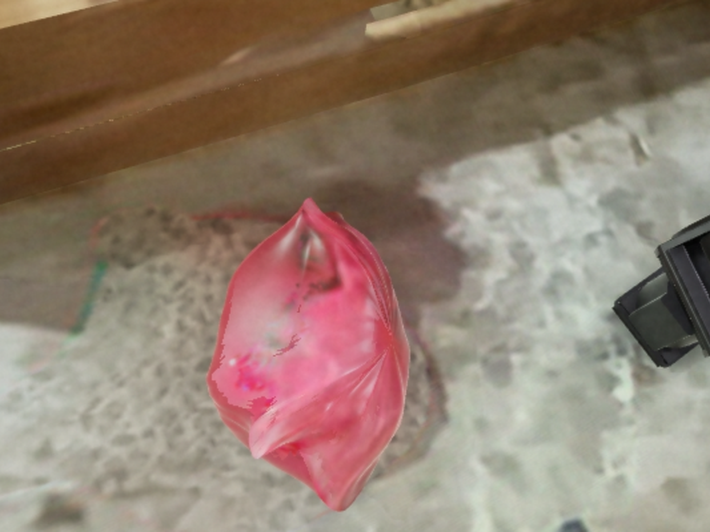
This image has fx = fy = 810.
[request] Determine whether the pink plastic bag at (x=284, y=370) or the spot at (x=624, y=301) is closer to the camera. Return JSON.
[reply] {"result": "pink plastic bag at (x=284, y=370)"}
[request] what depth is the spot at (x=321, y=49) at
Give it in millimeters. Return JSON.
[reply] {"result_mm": 580}
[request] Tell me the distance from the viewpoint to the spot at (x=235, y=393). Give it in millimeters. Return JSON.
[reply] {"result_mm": 492}
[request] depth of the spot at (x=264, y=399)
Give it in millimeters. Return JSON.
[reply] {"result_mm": 476}
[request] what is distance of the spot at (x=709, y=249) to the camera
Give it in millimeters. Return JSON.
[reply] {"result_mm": 541}
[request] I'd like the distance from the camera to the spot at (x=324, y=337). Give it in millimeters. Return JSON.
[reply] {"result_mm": 505}
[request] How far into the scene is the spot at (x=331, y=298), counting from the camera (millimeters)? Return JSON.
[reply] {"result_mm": 518}
